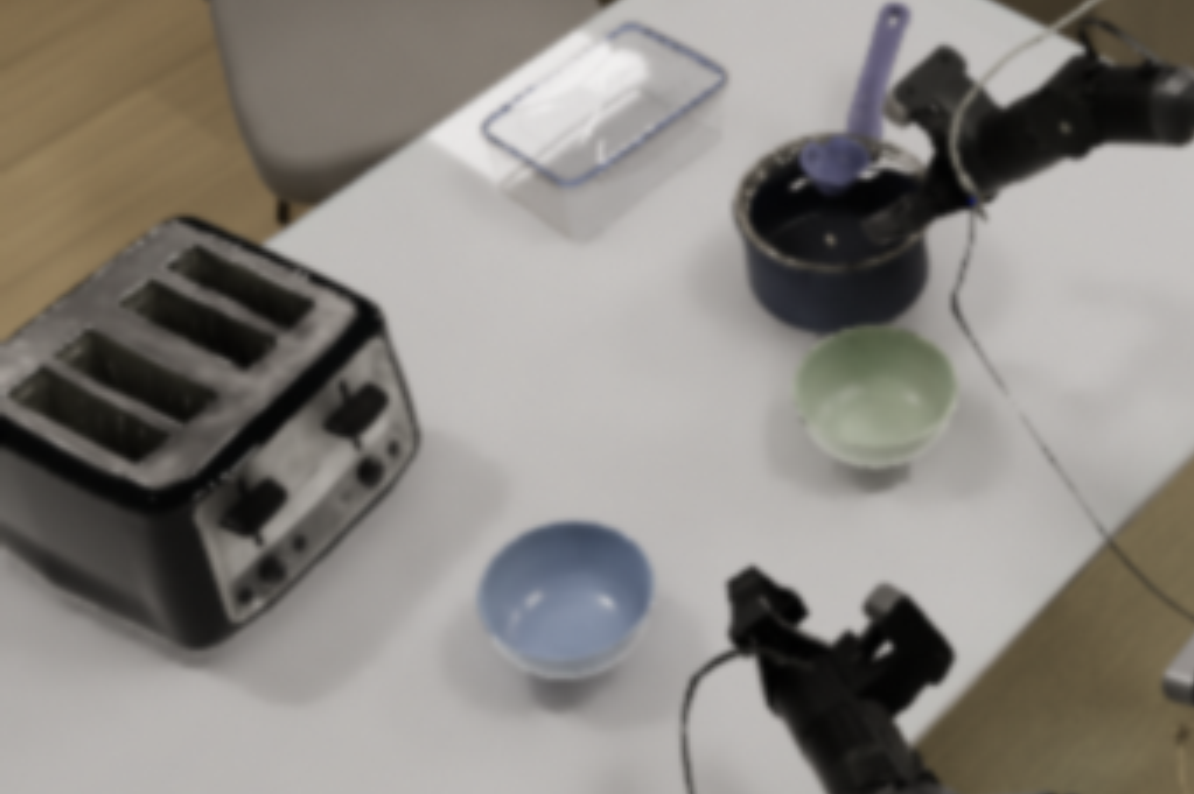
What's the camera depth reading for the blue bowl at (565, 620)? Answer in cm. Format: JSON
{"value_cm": 184}
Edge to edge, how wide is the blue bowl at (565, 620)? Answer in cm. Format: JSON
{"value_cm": 13}
